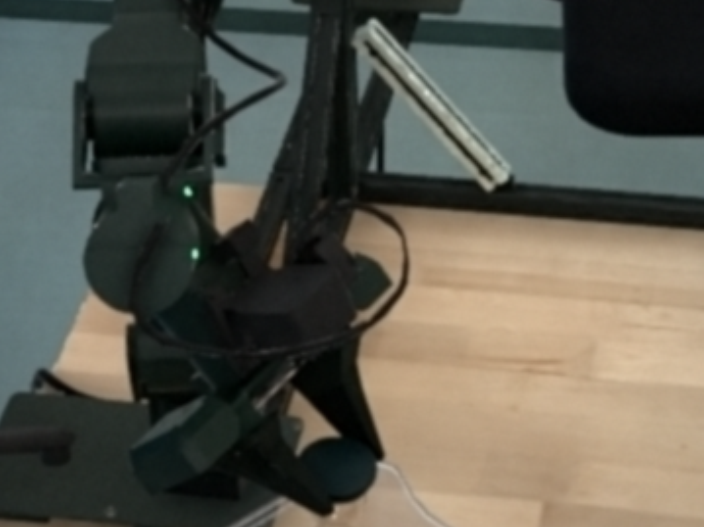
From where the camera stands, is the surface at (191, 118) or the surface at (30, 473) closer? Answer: surface at (191, 118)
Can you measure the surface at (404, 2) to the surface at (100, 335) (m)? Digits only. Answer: 0.49
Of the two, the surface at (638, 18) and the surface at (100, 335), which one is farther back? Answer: surface at (638, 18)
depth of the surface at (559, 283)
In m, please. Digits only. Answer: 2.10
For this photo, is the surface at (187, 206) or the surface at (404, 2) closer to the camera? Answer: surface at (187, 206)
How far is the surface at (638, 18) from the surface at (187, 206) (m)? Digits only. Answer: 1.49
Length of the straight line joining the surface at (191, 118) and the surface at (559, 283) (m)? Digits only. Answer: 0.65
